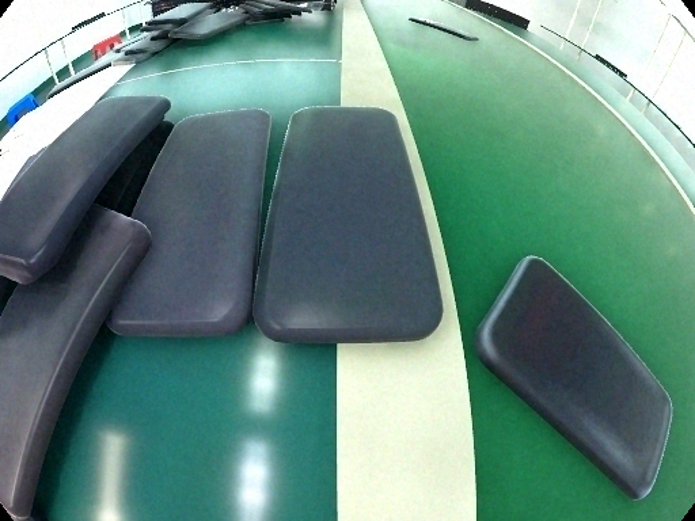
Camera distance of the dark grey slab at pixel 211,228?
Answer: 88 mm
What's the depth to pixel 183,134?
Answer: 117 mm
In this picture, how far from the camera is pixel 424,312?
Answer: 76 mm
I want to know how far the dark grey slab at pixel 211,228 is from pixel 325,186.
Answer: 42 mm
I'd like the distance from the camera to pixel 283,349.
Answer: 76 mm
